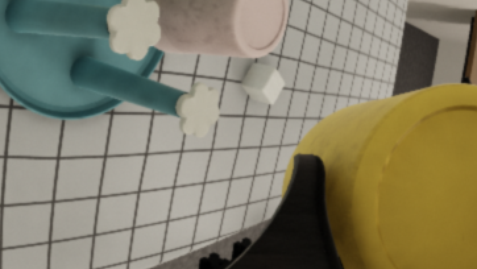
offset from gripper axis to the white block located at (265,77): 45 millimeters left, then 103 millimeters down
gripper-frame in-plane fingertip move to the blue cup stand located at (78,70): 184 millimeters left, then 39 millimeters down
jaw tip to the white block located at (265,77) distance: 368 millimeters
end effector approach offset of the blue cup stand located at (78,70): 188 millimeters
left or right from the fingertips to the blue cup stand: Left
